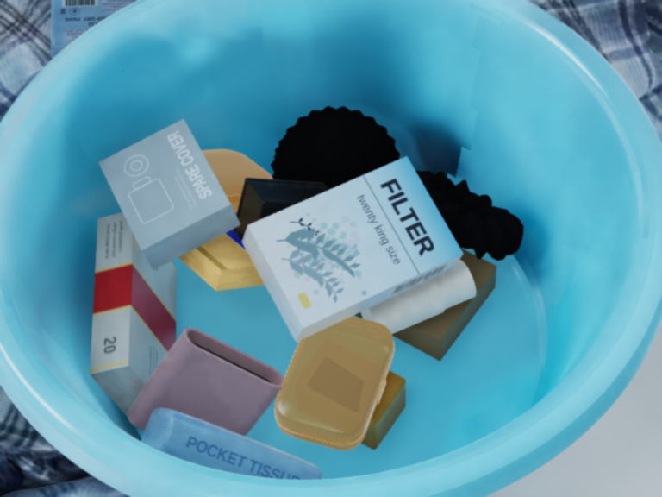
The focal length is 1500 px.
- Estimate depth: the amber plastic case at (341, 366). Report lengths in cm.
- Roughly 69.4 cm.
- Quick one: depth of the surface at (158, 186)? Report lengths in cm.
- I'd estimate 71.9 cm.
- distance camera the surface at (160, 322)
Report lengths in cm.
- Around 73.9 cm.
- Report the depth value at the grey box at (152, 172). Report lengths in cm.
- I'd estimate 72.4 cm.
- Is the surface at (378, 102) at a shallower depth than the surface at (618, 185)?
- No.
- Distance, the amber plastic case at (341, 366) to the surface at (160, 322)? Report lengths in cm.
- Roughly 10.1 cm in a straight line.
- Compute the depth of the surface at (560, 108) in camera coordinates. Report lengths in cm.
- Its depth is about 71.7 cm.
